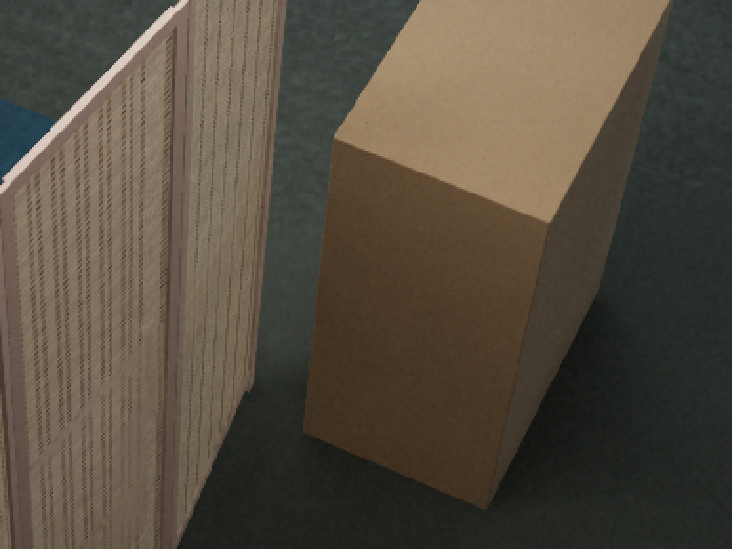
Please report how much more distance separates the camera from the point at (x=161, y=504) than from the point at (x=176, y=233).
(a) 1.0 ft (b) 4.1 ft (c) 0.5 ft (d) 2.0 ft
d
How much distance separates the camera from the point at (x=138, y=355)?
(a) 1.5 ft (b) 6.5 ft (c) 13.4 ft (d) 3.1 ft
c
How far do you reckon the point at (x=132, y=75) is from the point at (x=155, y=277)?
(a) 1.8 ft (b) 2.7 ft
a
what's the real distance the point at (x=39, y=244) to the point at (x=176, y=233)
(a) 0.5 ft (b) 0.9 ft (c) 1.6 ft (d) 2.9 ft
c
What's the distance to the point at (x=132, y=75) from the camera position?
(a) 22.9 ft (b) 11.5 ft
b
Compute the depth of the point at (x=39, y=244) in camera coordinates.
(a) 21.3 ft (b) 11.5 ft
b
